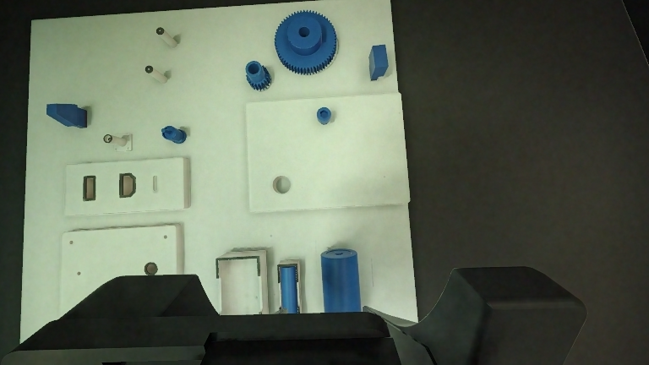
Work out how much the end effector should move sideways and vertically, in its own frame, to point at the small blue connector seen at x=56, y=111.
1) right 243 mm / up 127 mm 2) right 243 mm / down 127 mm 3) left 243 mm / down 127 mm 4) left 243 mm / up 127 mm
4) left 243 mm / up 127 mm
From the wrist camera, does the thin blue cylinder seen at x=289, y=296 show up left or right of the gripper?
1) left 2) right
1) left
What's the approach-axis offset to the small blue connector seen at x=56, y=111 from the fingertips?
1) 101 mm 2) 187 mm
1) 101 mm
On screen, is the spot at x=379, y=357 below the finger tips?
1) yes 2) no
1) yes
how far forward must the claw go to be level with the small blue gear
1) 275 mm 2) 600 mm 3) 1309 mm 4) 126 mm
4) 126 mm
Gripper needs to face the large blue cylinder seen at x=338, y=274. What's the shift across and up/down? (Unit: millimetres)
Right 11 mm / up 2 mm
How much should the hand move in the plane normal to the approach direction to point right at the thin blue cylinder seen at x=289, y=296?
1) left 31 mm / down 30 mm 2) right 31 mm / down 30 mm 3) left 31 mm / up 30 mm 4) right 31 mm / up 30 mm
1) left 31 mm / down 30 mm
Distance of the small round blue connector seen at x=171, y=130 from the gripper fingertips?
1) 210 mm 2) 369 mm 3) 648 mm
1) 210 mm
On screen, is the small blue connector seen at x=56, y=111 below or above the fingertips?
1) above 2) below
1) above
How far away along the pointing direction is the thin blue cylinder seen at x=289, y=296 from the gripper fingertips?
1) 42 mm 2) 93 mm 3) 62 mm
1) 42 mm
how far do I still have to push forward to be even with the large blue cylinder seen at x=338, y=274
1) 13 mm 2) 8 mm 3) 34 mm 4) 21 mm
3) 34 mm
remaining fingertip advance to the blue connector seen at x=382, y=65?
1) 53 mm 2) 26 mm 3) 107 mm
3) 107 mm
